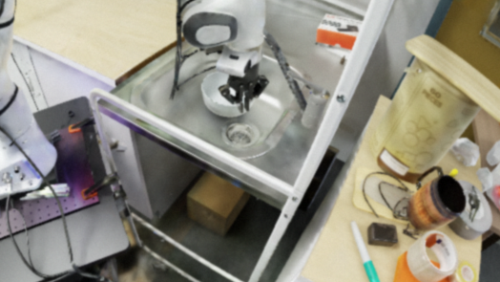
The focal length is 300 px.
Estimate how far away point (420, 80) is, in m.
0.511
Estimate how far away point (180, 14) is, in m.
0.576
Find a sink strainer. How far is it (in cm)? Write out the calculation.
Location: (238, 138)
Edges: (227, 134), (252, 134)
Span in the image = 252 - 227 = 25 px
True span ~ 7.9 cm
Distance from the camera = focal length * true span / span in the image = 300 * 7.9 / 25 = 94.8 cm
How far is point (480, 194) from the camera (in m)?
0.616
